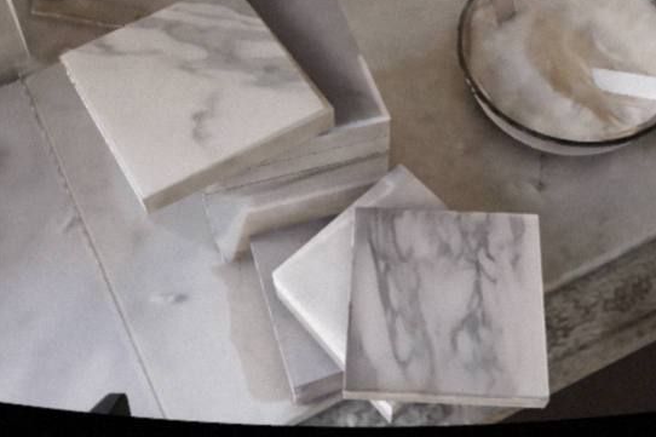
* **the veined marble tile seen at [442, 293] side relative to gripper (left/right):** Right
* **the marble tile seen at [219, 109] L-R distance from jaws:** Left by 78 millimetres
* **the point at [70, 236] left/right from fingers:** Left by 190 millimetres
